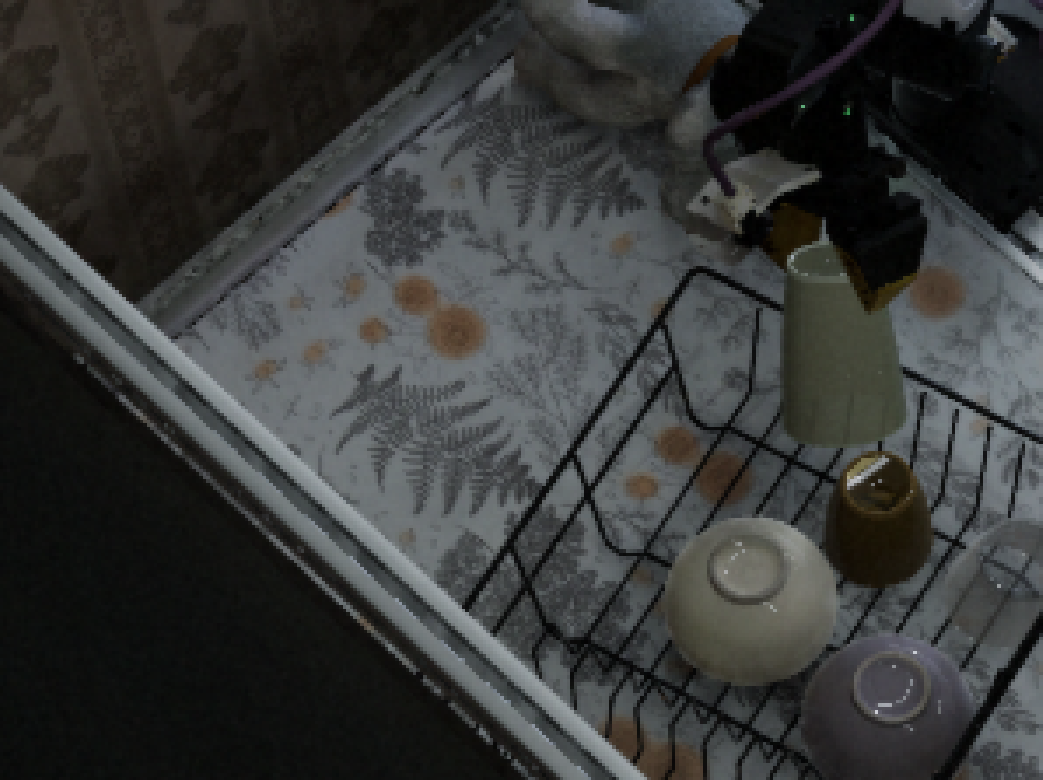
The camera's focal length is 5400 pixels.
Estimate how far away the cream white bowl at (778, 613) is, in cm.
356.8
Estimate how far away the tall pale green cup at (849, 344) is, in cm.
341.1
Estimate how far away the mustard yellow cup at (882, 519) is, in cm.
358.3
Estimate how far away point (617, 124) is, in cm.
376.0
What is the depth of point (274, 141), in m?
3.775
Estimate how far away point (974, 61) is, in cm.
362.6
